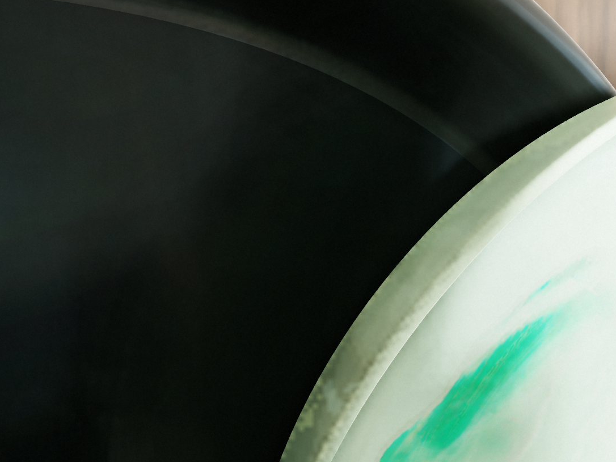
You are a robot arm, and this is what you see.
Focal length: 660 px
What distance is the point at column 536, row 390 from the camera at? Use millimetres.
Around 123 millimetres.
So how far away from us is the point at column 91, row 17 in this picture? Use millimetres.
Its depth is about 82 millimetres.
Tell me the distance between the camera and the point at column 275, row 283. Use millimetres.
Estimated at 105 millimetres.
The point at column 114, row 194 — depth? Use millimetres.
Its depth is about 88 millimetres.
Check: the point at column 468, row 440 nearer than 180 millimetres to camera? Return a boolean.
True
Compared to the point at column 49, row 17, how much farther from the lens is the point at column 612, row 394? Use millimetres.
The point at column 612, row 394 sits 53 millimetres further back.
